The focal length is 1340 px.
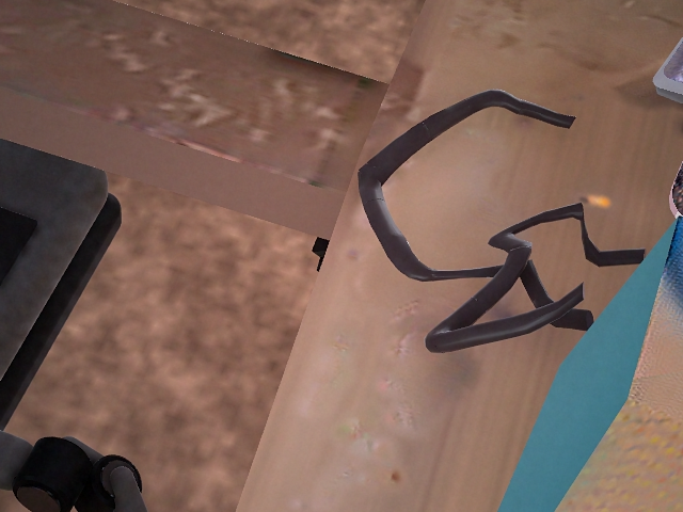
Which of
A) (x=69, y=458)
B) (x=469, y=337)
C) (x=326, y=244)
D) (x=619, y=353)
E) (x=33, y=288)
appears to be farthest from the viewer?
(x=326, y=244)

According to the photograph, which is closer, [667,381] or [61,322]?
[667,381]

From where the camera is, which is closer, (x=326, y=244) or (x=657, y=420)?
(x=657, y=420)

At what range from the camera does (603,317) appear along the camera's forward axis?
65.0 cm

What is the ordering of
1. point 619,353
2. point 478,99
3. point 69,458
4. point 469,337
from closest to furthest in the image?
point 619,353 → point 469,337 → point 478,99 → point 69,458

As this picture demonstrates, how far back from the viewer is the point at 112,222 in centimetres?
174.9

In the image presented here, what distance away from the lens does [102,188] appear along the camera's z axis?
168.6 centimetres

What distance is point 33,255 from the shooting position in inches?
62.54

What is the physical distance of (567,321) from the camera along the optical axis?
2.219 ft

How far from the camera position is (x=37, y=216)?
161.7cm

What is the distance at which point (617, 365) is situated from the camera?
59.5cm

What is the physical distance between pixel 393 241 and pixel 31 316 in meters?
0.926

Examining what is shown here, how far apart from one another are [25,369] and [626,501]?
116.6 cm

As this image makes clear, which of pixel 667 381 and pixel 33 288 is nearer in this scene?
pixel 667 381

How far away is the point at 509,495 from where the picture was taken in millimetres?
622

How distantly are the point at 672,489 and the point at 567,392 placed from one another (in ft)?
0.317

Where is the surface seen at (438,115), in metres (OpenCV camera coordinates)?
(0.059, -0.085, 0.813)

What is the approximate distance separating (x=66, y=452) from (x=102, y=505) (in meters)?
0.065

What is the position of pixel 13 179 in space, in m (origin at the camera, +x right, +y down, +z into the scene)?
(-0.403, -0.094, 1.645)

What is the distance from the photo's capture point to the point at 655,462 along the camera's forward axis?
21.76 inches

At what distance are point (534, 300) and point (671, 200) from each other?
0.107 metres

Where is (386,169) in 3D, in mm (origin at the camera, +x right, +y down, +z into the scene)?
(27, -52, 803)

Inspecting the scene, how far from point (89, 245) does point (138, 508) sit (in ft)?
1.553
